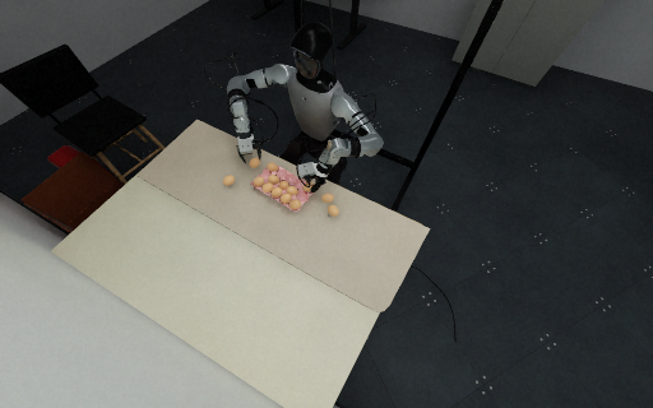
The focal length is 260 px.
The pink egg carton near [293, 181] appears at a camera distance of 1.1m.
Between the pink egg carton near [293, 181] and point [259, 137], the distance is 1.4m.
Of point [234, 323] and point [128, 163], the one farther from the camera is point [128, 163].
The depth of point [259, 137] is 2.3m.
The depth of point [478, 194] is 2.0m.
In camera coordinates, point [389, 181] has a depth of 2.1m.
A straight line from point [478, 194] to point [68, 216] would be 3.0m long.
